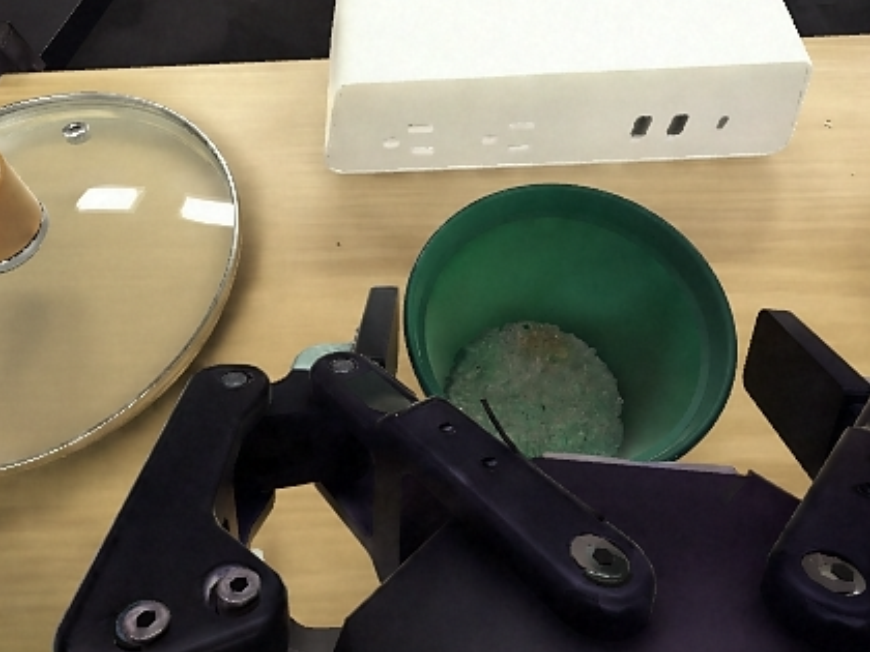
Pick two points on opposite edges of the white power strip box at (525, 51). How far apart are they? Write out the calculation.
Physical span ≈ 16.6 cm
Edges: (329, 61), (801, 39)
Apparent span = √((801 - 329)² + (61 - 39)²) = 473 px
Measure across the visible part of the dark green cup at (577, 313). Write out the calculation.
Physical span ≈ 7.5 cm
Edges: (414, 261), (737, 365)
Apparent span = √((737 - 414)² + (365 - 261)²) = 339 px
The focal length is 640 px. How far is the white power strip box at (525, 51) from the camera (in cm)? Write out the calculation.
Distance = focal length · physical span / apparent span = 640 · 16.6 / 473 = 22.5 cm
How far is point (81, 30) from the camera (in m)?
0.40
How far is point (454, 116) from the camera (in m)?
0.24
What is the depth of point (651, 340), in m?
0.18
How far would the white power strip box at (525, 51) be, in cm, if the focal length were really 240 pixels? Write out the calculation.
Distance = focal length · physical span / apparent span = 240 · 16.6 / 473 = 8.4 cm
